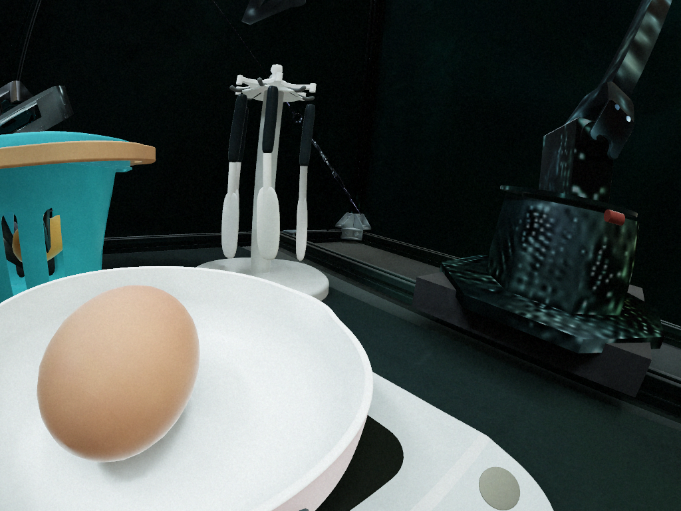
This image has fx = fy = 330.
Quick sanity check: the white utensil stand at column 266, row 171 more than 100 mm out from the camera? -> yes
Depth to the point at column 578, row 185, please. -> about 182 mm
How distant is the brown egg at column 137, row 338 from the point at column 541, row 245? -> about 228 mm
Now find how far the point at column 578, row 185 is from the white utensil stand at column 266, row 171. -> about 239 mm
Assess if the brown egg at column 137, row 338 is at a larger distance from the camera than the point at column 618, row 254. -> no
